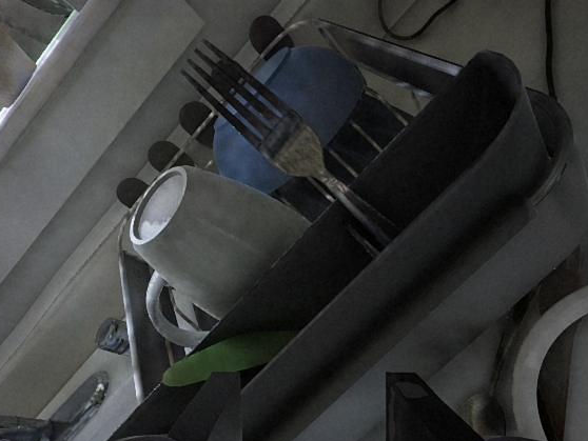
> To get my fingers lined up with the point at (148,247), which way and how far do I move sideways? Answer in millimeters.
left 85 millimeters
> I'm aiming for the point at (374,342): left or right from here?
right
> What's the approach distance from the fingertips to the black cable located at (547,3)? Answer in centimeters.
27.6 centimeters
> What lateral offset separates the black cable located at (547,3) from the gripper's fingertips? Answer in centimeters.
right 22.7 centimeters
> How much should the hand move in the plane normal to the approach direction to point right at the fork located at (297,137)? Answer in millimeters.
left 3 millimeters and up 95 millimeters
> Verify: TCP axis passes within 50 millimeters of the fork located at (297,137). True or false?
false
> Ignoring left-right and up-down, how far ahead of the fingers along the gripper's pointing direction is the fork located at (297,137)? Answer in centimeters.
10.4 centimeters
